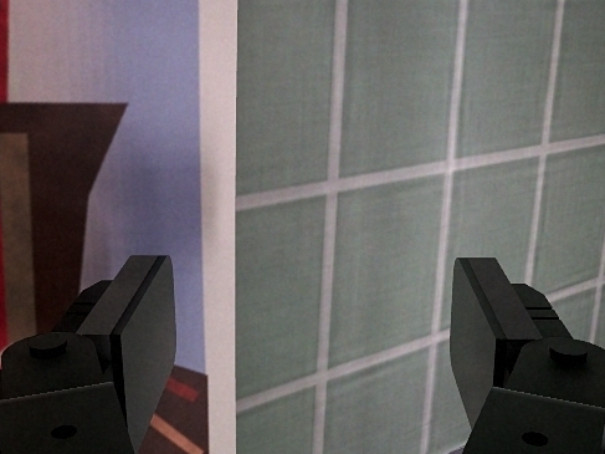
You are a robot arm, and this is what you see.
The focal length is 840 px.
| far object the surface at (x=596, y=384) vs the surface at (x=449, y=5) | surface at (x=449, y=5) |
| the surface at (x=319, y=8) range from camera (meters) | 0.179 |
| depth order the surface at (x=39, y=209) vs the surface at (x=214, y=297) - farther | surface at (x=214, y=297) |
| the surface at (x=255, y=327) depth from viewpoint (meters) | 0.190 |
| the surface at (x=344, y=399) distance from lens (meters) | 0.215 |
